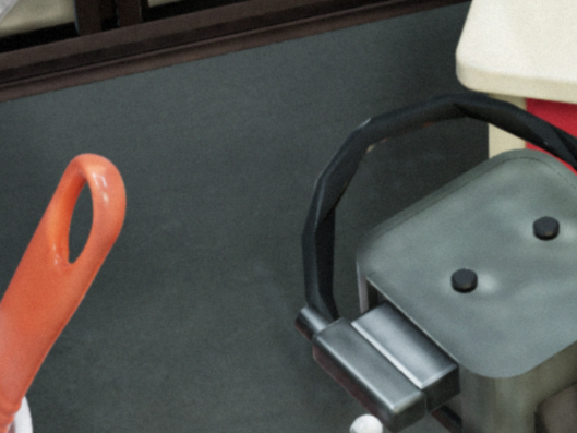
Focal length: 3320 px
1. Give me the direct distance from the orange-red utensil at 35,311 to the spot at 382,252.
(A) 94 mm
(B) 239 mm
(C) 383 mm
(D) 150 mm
D
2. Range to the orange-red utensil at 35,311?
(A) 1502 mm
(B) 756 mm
B
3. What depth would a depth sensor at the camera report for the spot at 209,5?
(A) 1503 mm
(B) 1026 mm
B
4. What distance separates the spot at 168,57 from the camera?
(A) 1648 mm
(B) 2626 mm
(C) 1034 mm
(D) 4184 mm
C
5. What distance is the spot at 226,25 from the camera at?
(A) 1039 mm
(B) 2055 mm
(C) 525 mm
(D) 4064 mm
A
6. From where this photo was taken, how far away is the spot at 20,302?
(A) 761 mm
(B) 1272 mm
A
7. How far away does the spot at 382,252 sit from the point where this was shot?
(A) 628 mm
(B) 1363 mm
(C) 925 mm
A
